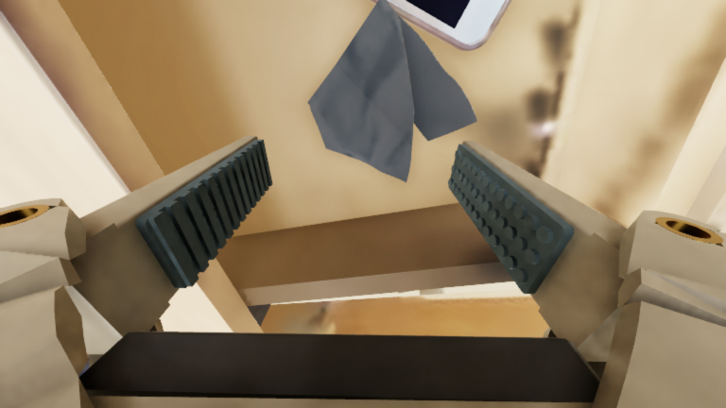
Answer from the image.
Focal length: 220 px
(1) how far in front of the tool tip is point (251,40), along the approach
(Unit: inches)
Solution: Roughly 2.6 in.
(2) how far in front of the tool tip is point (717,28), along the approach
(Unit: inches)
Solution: Roughly 0.2 in.
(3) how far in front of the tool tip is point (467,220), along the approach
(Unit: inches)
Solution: Roughly 1.3 in.
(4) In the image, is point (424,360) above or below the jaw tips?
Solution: Below.
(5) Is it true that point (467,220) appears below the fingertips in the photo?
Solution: Yes.
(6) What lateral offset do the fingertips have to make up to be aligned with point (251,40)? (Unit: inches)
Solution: 2.6 in to the left.
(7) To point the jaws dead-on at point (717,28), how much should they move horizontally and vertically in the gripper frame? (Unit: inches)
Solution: 5.1 in to the right and 1.8 in up.
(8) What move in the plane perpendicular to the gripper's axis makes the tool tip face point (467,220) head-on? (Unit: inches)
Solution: 3.0 in to the right and 2.4 in down.
